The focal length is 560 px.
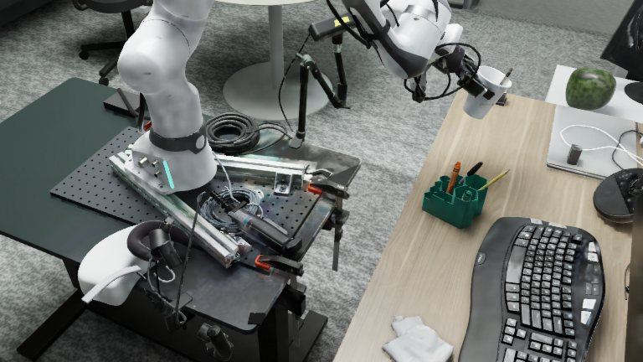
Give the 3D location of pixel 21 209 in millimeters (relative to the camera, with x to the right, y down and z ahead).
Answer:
(-717, 67, 1337)

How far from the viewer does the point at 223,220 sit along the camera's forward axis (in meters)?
1.272

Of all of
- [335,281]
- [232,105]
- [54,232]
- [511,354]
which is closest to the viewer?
[511,354]

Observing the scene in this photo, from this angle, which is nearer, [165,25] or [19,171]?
[165,25]

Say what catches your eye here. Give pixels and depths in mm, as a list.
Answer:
- green holder [431, 204]: 1335 mm
- silver laptop [600, 162]: 1489 mm
- light grey cloth [422, 345]: 1068 mm
- white paper cup [475, 106]: 1359 mm
- black keyboard [547, 266]: 1173 mm

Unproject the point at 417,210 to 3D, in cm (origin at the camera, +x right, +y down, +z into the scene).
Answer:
(23.3, 7.2, 136.3)

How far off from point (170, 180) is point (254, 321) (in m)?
0.387

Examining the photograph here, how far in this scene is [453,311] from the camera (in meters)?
1.142

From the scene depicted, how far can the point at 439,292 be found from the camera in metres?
1.179

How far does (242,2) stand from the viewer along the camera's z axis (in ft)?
7.591

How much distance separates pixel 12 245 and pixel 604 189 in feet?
6.983

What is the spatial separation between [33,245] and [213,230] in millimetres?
417

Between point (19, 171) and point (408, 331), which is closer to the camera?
point (408, 331)

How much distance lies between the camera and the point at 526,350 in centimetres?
103.2

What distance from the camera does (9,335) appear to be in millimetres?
1930

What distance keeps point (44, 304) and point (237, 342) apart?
2.436 ft

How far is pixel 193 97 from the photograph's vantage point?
3.880 ft

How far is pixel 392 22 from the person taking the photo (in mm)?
1210
